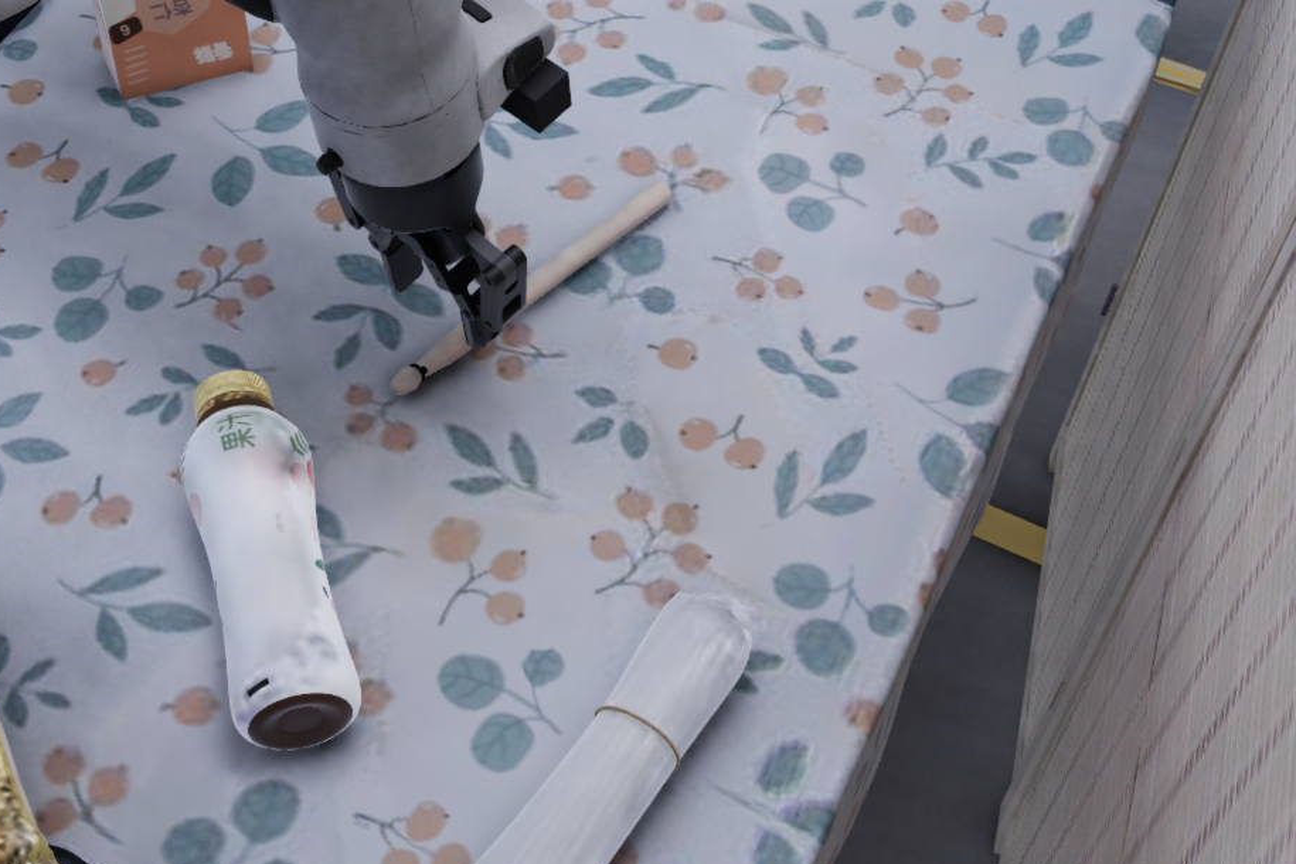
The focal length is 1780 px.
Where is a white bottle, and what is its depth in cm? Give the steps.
Position in the image: (292, 605)
Edges: (214, 581), (322, 558)
Size in the image = √((322 − 214)² + (581 − 558)²) = 110 px
Real size ≈ 5.7 cm
Depth = focal length × real size / size in the image = 1780 × 5.7 / 110 = 92.2 cm
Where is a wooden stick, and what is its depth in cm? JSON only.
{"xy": [563, 266], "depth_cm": 110.8}
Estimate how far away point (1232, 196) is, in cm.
130.4
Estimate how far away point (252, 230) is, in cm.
113.4
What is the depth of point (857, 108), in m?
1.221
